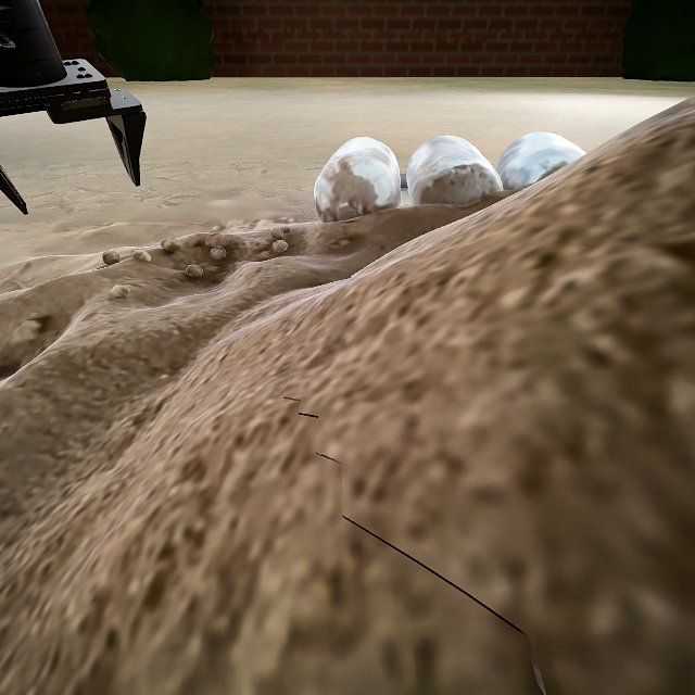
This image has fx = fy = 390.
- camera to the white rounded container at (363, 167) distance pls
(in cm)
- Its depth is about 50.8 cm.
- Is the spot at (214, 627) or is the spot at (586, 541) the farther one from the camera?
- The spot at (214, 627) is further.
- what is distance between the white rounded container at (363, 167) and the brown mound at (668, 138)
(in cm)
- About 45.4 cm, straight-line.
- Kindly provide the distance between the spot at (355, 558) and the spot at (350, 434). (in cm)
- Straight line: 2.9 cm.
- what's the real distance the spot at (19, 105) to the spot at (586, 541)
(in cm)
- Estimated: 43.1 cm.
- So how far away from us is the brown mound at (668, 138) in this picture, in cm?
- The brown mound at (668, 138) sits about 9.7 cm away.
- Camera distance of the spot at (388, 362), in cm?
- I'd say 11.1 cm.
